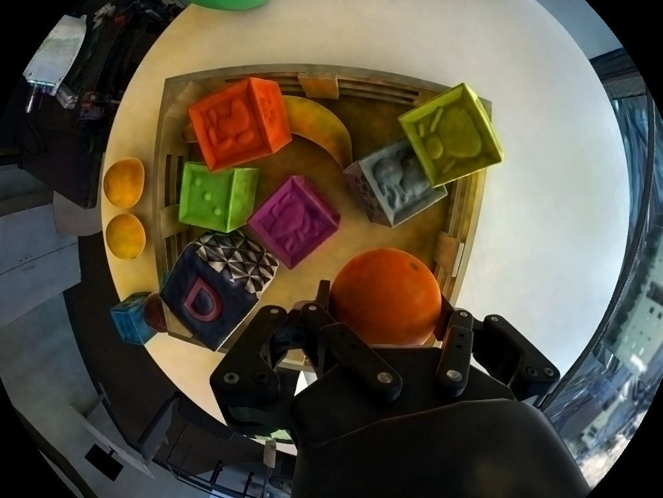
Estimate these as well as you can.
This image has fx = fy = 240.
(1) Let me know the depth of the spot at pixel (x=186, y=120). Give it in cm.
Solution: 20.1
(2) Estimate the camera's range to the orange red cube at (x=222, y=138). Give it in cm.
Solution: 14.6
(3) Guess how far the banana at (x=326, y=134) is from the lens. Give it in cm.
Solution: 18.9
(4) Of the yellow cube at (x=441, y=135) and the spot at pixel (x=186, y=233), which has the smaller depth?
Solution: yellow cube at (x=441, y=135)
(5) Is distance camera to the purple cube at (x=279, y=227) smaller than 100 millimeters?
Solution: no
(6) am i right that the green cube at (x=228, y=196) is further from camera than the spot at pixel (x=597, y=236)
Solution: no
